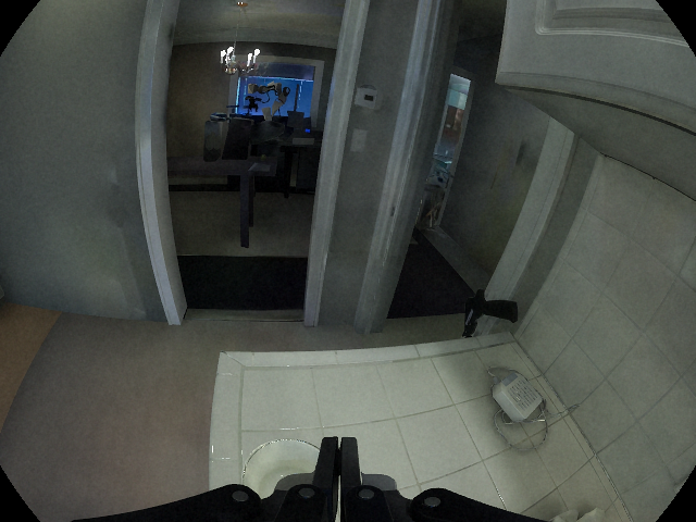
**Question:** What's the distance to the spot at pixel 339,338 from the camera position? Give it in meters.
**Answer:** 1.709 m.

**Question:** Which one's further back, the white power adapter @ 522,406 or the black clamp @ 479,302?
**Answer:** The black clamp.

**Question:** Say the depth of the spot at pixel 659,268. Give it in meters.
**Answer:** 0.234 m.

**Question:** How far does the camera sit from the spot at pixel 301,417? Give it in meters.
**Answer:** 0.350 m.

